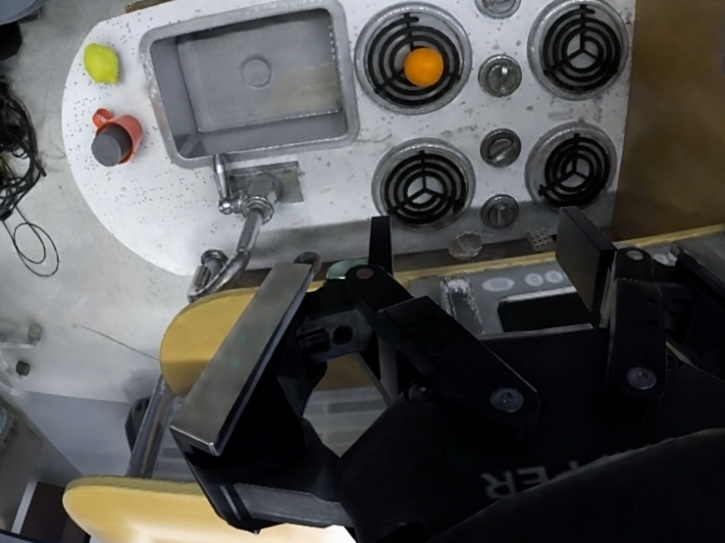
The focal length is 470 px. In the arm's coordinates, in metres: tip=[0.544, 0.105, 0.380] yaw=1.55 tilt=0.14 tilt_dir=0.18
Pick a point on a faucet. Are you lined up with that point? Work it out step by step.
Faucet: at (248, 227)
Where the gripper would land: (402, 34)
Offset right in the picture ≈ -0.176 m
Offset up in the picture ≈ -0.170 m
Picture right, in the arm's axes = (cos(yaw), sin(yaw)) = (cos(1.55), sin(1.55)) = (0.021, 1.000)
Picture up, in the arm's axes = (-sin(yaw), cos(yaw)) = (-1.000, 0.021)
Move = offset right × picture right + offset up × picture up = -0.176 × (0.021, 1.000) + (-0.170) × (-1.000, 0.021) = (0.166, -0.180) m
New position = tip + move = (0.544, 0.105) + (0.166, -0.180) = (0.710, -0.075) m
Distance to move = √(0.166² + (-0.180)²) = 0.245 m
Lined up (within 0.02 m)? 0.245 ≥ 0.02, so no
